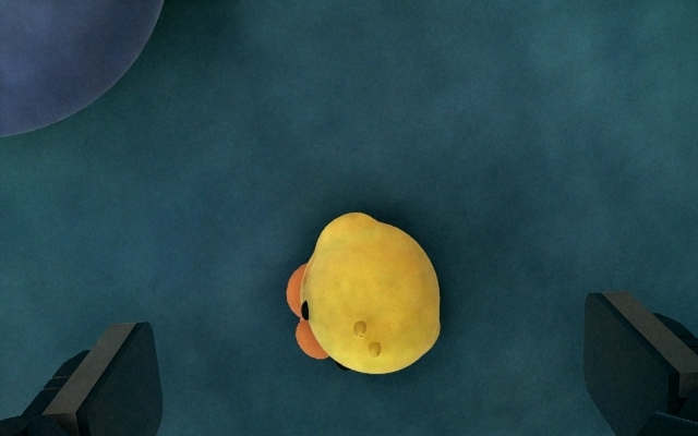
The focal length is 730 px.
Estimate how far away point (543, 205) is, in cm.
16.7
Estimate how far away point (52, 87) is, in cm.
10.7
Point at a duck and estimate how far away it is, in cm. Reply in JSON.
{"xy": [358, 321], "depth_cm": 14.4}
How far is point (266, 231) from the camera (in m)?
0.169
